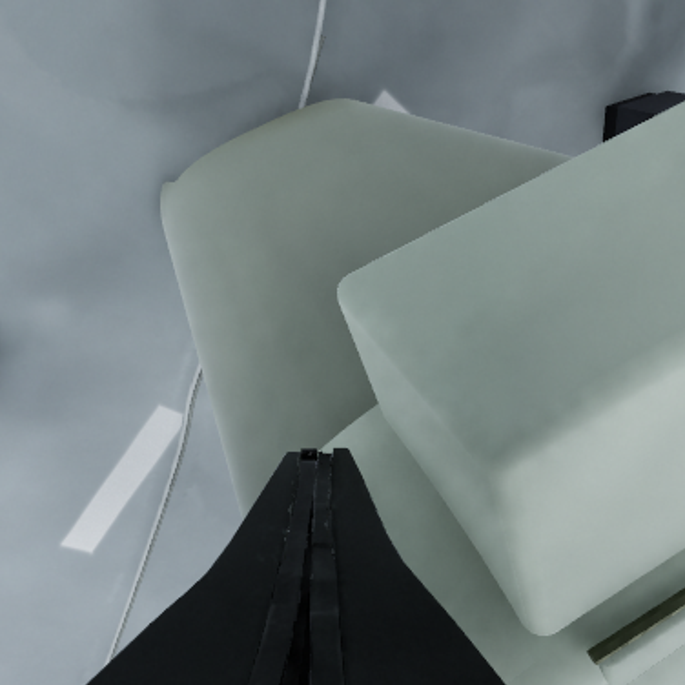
Checking: how far is point (330, 219) from my camera right now? Answer in metres. It's 0.232 m away.
What's the z-distance of point (454, 611) from the camera? Answer in metres. About 0.100 m from the camera.
Tell me how much more distant point (272, 79) is than point (613, 184). Answer in metres. 0.314 m, approximately.
Tell me the distance from the camera to point (323, 489). Answer in metres. Around 0.081 m.
Along the viewing direction, how far away is point (396, 53)? Answer in metres. Roughly 0.441 m.
From where this photo was taken, how far away is point (92, 246)? Answer in metres. Its depth is about 0.426 m.
